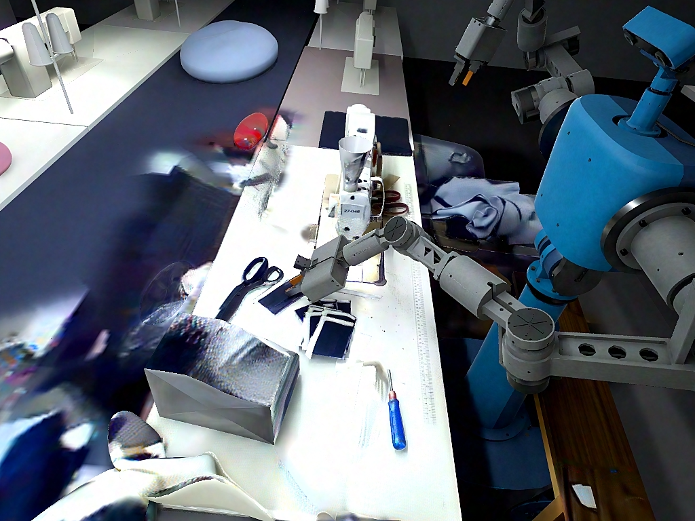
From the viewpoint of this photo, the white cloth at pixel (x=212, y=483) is 61.6cm away.
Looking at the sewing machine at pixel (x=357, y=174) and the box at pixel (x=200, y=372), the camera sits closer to the box.
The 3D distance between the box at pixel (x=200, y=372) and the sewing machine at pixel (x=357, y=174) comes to 48.9cm.
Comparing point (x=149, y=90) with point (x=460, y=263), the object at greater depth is point (x=149, y=90).
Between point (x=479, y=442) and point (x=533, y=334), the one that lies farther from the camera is point (x=479, y=442).
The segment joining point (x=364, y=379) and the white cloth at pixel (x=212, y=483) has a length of 32.1cm.
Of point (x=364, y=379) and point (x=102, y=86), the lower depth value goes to point (x=364, y=379).
